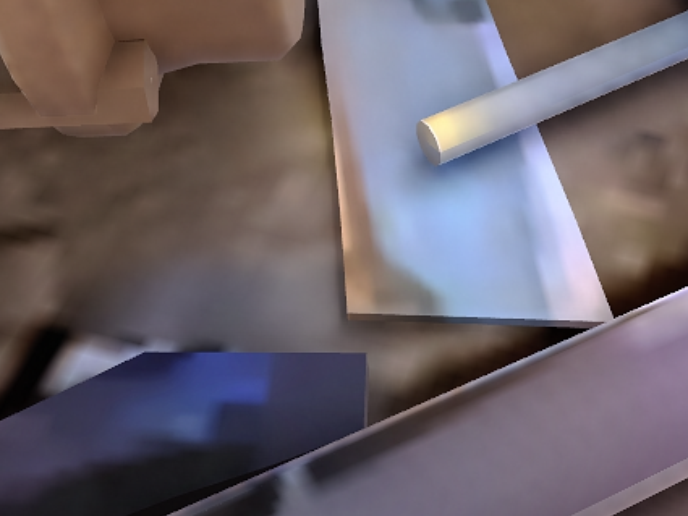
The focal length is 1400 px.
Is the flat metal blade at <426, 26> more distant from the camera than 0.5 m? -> nope
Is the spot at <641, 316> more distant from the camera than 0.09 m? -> yep
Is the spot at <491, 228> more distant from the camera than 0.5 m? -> nope
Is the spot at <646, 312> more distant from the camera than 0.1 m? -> yep
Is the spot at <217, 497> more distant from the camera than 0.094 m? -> yep
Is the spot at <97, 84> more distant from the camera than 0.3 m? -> nope
